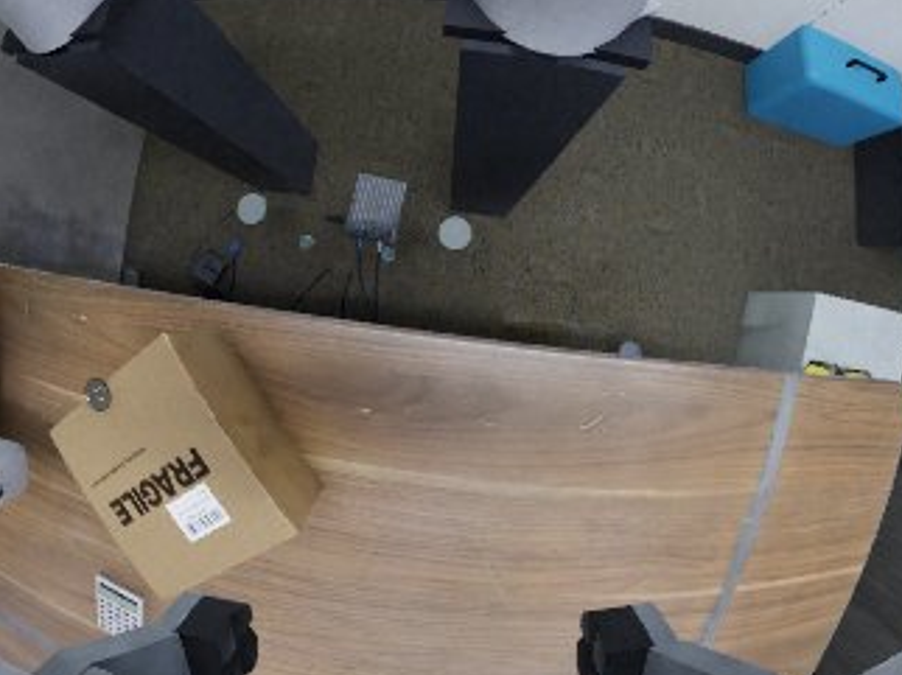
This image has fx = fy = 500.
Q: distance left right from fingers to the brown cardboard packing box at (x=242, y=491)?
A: Left by 124 mm.
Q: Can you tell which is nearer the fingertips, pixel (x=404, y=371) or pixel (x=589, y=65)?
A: Pixel (x=404, y=371).
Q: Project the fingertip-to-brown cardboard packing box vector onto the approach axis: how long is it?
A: Around 197 mm.
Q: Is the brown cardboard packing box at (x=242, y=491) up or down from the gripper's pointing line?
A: Down.
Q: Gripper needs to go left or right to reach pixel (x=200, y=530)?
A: Left.
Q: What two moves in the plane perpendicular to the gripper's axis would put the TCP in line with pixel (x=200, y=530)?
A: Left by 161 mm, down by 89 mm.
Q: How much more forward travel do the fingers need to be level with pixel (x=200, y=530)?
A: Around 198 mm.
